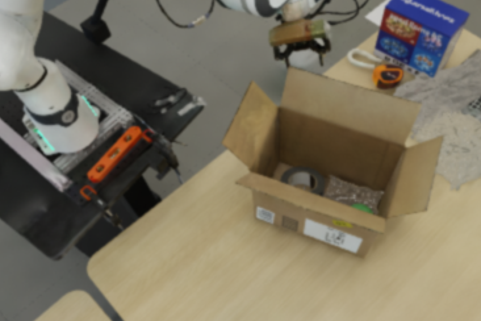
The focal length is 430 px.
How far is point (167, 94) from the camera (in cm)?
130.1
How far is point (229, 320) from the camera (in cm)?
111.0
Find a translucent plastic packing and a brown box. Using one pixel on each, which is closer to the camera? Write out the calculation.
Translucent plastic packing: pixel (464, 132), depth ≈ 133.4 cm
Brown box: pixel (334, 133), depth ≈ 109.3 cm
Depths: 109.3 < 133.4
Closer: brown box
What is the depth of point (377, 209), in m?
1.238
